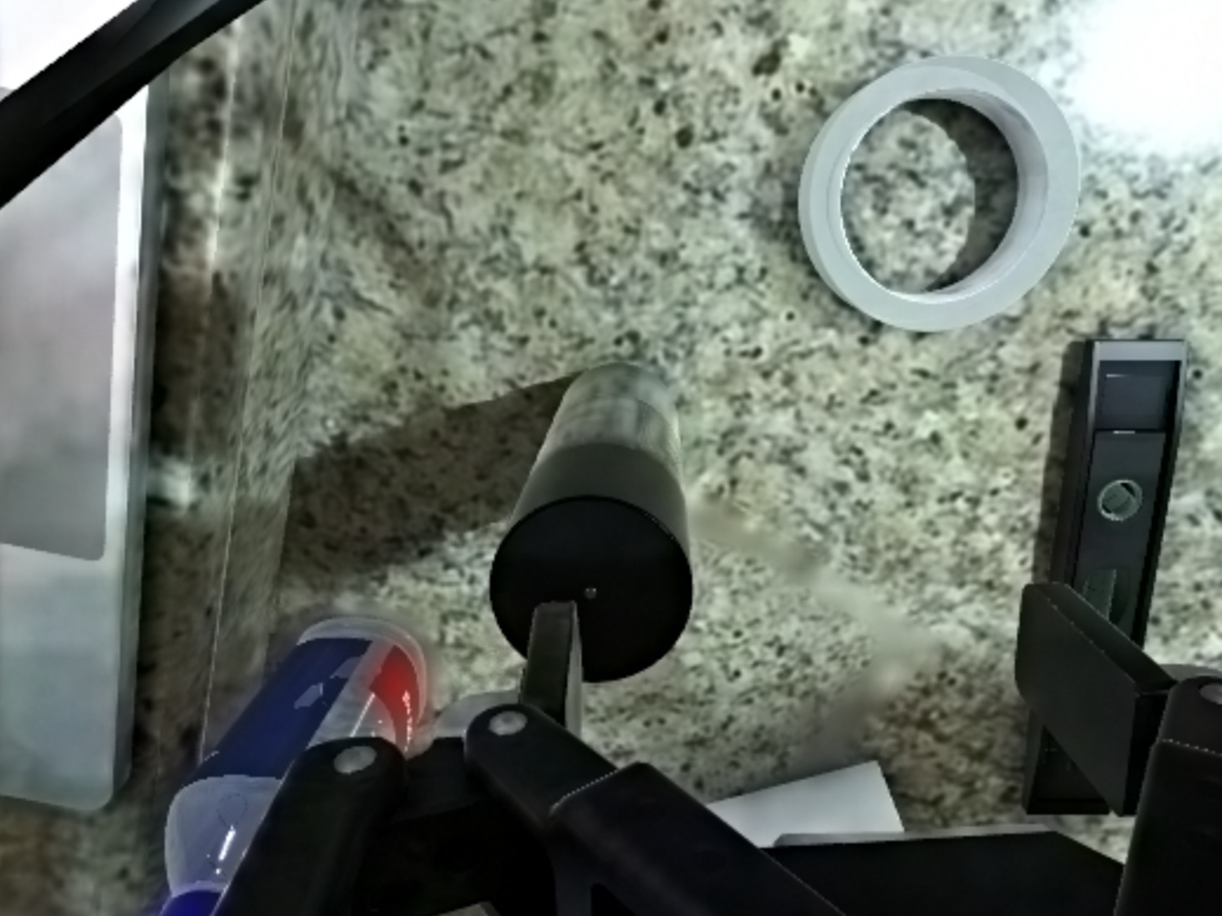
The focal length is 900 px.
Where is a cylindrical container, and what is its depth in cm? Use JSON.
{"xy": [599, 415], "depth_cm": 29.4}
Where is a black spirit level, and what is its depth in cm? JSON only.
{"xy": [1088, 538], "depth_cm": 38.7}
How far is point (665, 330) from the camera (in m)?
0.381
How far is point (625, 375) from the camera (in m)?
0.358
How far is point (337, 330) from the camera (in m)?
0.384
